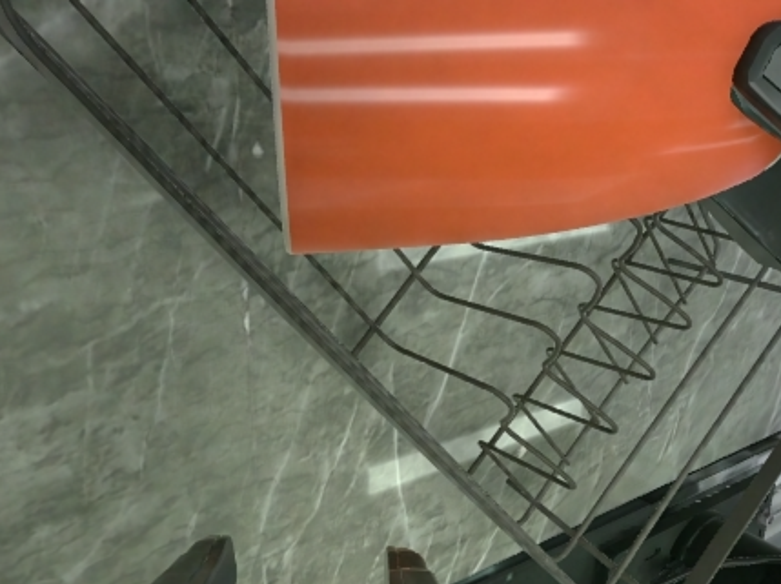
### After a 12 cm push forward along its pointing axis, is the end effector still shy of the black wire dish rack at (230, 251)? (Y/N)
N.

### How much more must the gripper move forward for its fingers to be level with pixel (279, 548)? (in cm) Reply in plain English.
Along the tool axis, pixel (279, 548) sits beyond the tool tip by 14.0 cm.

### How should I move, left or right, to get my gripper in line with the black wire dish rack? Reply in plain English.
To grasp the black wire dish rack, the jaws have to slide left.

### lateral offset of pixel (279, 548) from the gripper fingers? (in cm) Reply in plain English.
The left/right gap between the gripper fingers and pixel (279, 548) measures 2.9 cm left.

